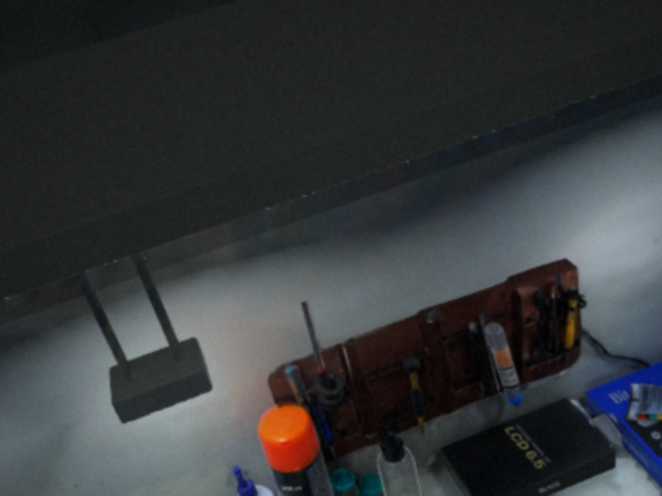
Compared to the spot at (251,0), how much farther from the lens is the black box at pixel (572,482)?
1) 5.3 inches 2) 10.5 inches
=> 2
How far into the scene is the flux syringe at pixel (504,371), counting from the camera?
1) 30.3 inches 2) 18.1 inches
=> 1
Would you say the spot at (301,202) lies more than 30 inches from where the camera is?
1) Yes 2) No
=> 2
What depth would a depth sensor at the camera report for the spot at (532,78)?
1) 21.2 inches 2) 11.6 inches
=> 2
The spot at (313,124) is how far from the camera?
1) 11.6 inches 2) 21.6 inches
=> 1
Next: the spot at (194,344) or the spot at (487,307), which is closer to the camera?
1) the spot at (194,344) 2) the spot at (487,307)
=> 1
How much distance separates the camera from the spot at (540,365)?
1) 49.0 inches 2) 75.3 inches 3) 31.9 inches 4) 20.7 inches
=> 3
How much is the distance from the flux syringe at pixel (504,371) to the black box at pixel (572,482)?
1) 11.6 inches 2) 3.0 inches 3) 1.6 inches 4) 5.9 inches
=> 4
